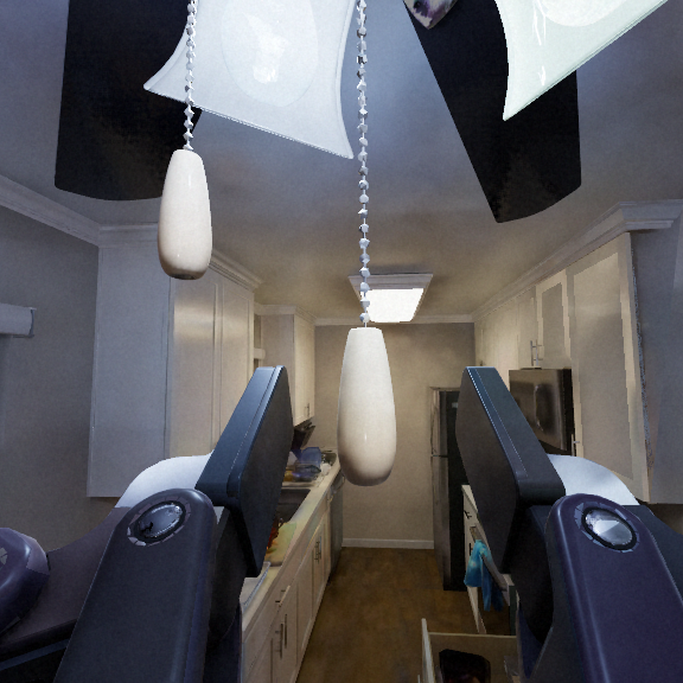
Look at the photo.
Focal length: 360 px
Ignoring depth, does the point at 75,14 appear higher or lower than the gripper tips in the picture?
In the picture, the point at 75,14 appears higher than the gripper tips.
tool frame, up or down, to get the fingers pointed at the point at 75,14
You'd move up.
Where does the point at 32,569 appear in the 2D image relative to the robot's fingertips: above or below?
In the 2D image, the point at 32,569 is below the robot's fingertips.
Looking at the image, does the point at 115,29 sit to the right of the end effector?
No.
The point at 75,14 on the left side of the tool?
Yes.
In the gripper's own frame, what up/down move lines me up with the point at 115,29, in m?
You'd move 0.156m up.
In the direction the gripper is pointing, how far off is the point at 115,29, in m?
0.339m forward.
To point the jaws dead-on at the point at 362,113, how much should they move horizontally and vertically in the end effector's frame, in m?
It's 0.003m left and 0.065m up.
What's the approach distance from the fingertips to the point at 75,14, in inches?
About 12.6in, forward only.
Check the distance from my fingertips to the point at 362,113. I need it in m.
It's 0.080m.
